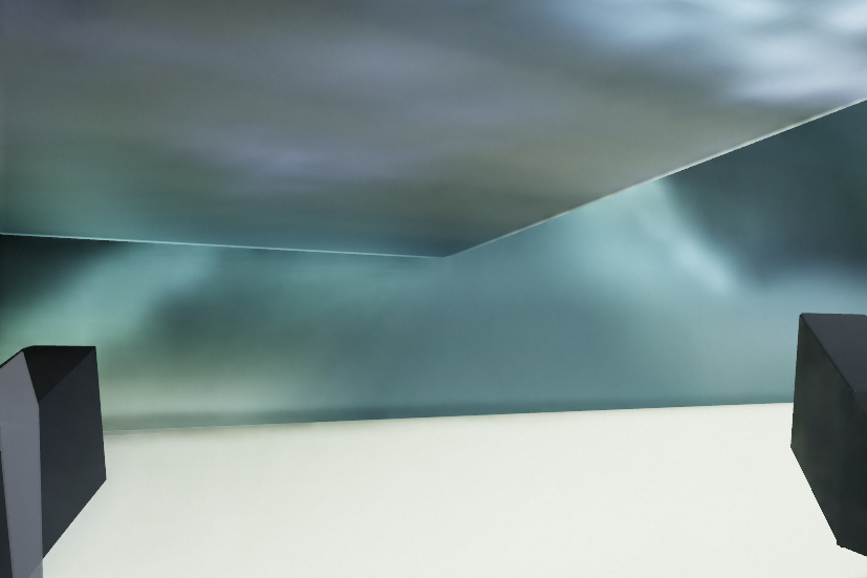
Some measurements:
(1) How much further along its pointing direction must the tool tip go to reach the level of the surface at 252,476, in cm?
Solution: About 4.7 cm along the axis.
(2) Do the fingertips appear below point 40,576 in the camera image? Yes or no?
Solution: No.
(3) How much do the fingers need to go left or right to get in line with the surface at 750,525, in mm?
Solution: About 56 mm to the right.
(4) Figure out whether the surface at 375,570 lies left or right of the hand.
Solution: Looks like left.
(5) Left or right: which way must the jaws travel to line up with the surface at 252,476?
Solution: My answer: left.
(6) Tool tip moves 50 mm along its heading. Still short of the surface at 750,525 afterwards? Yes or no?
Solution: Yes
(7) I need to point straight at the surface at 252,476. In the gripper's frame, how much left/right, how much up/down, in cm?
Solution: You'd move 3.4 cm to the left and 3.4 cm down.
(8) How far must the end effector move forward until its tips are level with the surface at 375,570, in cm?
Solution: 5.3 cm.
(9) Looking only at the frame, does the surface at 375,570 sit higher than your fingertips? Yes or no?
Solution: No.
